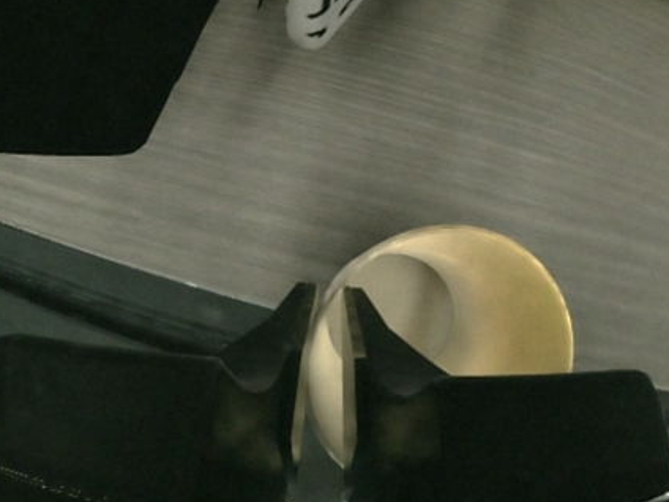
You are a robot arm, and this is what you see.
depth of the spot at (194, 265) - 244 mm
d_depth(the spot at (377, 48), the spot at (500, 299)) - 76 mm
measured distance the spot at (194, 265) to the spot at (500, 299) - 158 mm
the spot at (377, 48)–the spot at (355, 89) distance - 28 mm
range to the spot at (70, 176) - 241 mm
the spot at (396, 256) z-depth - 224 mm
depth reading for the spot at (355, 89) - 243 mm
